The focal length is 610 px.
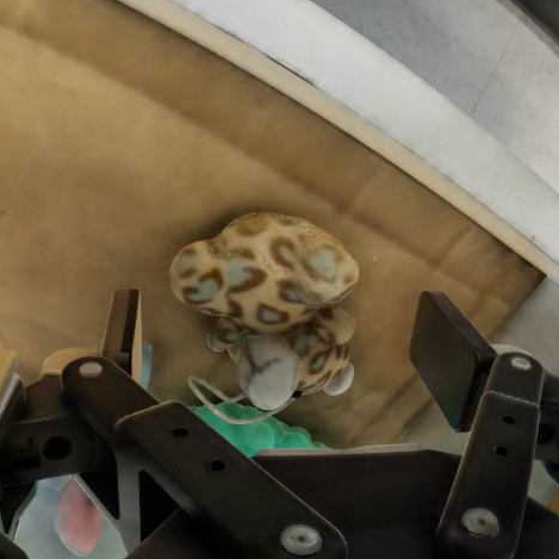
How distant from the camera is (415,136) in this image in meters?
0.103

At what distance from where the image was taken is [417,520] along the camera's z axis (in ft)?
0.277

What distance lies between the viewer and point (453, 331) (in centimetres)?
14.5

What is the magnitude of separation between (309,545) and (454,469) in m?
0.036

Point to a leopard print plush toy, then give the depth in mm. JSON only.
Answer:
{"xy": [300, 267], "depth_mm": 153}

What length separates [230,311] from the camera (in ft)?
0.550

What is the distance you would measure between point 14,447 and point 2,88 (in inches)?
3.83

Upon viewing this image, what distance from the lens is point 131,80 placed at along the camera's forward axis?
0.150m

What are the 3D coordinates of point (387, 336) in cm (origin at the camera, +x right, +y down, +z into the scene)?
(3.8, 1.9, 20.7)

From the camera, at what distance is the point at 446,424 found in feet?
0.675

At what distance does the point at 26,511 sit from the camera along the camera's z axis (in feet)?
0.570

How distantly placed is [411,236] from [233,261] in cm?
6.1

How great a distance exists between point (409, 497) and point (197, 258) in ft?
0.296

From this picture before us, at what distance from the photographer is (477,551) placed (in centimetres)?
7.2

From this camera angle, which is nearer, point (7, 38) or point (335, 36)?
point (335, 36)

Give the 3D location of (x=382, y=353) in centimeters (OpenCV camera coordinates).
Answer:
(3.6, 2.6, 21.1)

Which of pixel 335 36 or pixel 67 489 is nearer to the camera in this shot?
pixel 335 36
